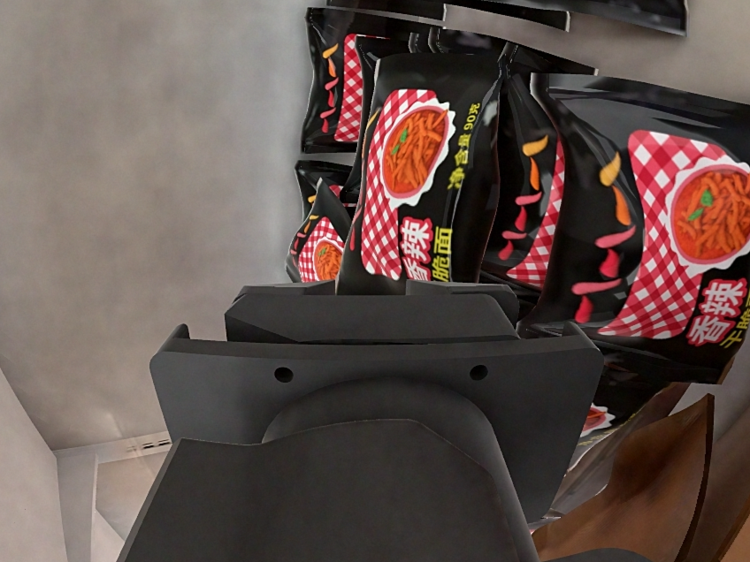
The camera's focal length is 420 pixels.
fingertips—point (551, 266) distance? Round it.
About 9 cm

